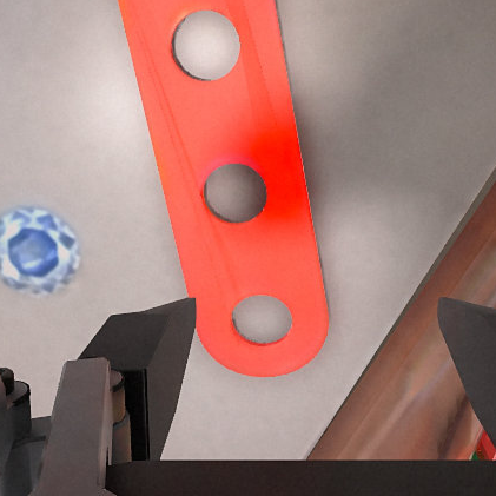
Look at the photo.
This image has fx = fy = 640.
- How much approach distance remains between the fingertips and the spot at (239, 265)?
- 3 inches
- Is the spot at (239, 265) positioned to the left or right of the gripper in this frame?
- Left
